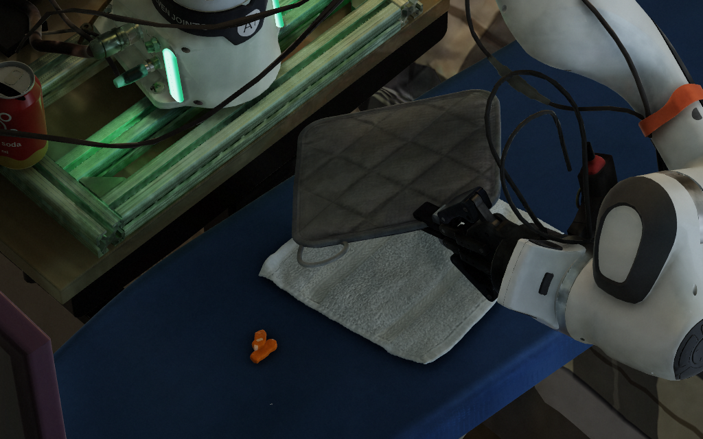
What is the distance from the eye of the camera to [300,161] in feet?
9.207

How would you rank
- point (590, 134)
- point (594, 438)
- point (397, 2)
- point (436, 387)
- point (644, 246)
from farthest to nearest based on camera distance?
point (594, 438) → point (397, 2) → point (590, 134) → point (436, 387) → point (644, 246)

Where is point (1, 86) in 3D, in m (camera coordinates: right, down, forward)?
(-0.372, -0.142, 2.948)

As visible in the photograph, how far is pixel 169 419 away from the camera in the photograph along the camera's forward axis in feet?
8.999

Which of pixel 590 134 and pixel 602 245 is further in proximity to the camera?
pixel 590 134

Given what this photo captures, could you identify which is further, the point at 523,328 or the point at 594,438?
the point at 594,438

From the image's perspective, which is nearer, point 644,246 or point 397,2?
point 644,246

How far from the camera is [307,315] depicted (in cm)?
282.5

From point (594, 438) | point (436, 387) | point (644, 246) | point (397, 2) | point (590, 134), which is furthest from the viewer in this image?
point (594, 438)

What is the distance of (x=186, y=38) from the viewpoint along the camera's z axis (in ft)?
9.845

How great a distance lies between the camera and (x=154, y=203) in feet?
9.948

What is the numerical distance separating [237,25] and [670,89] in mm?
421

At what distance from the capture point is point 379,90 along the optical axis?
136.59 inches

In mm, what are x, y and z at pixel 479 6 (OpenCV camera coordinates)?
(155, -258, 3370)

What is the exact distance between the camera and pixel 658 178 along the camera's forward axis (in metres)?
2.453

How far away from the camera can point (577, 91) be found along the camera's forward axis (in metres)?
3.019

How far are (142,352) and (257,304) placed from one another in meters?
0.130

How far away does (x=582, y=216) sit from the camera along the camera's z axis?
257.3 centimetres

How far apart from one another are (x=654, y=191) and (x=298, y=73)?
762 mm

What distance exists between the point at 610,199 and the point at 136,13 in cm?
78.6

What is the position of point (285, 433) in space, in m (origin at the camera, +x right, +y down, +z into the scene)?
(-0.065, 0.210, 2.729)

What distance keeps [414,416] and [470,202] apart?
0.865 feet

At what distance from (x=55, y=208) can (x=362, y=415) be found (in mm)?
474
